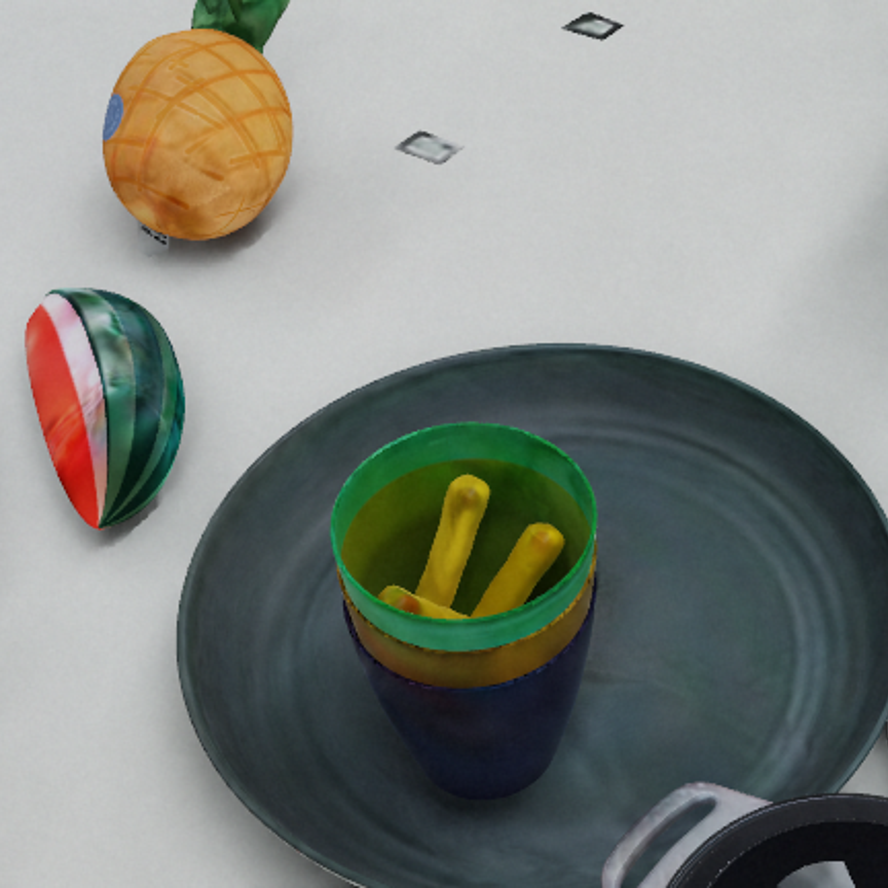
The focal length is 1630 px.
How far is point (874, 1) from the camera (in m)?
0.902
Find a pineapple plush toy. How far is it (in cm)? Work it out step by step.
Location: (216, 167)
Edge pixels: (102, 130), (291, 124)
Size in pixels = √((291 - 102)² + (130 - 124)²) = 189 px
Physical size ≈ 8.1 cm
Distance from the camera = focal length · physical size / size in pixels = 1630 · 8.1 / 189 = 69.9 cm
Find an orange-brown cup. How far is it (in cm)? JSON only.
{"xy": [539, 644], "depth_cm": 46.6}
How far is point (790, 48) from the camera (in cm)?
86.8
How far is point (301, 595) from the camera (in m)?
0.596
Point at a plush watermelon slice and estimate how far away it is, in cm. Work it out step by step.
Location: (122, 445)
Edge pixels: (39, 419), (182, 383)
Size in pixels = √((182 - 39)² + (419 - 383)²) = 147 px
Physical size ≈ 5.8 cm
Distance from the camera = focal length · physical size / size in pixels = 1630 · 5.8 / 147 = 64.3 cm
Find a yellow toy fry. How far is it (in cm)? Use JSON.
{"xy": [541, 543], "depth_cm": 49.3}
